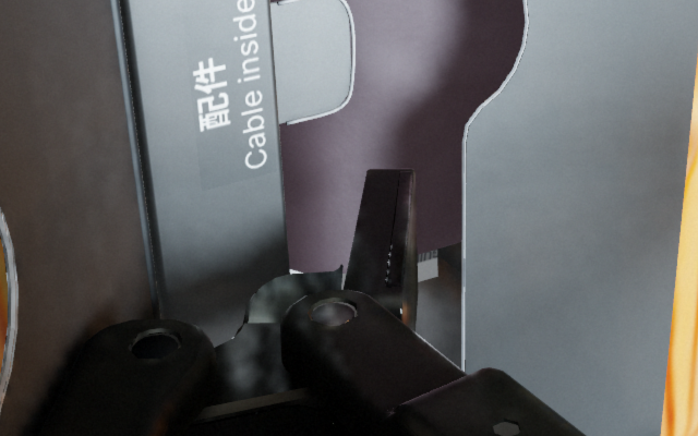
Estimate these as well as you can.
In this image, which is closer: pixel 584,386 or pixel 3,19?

Pixel 3,19.

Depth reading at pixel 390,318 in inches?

4.5 inches.

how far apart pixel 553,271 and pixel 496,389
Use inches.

3.4 inches.

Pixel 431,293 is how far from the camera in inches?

8.8 inches.

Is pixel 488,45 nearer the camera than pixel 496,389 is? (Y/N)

N.

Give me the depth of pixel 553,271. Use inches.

7.1 inches.

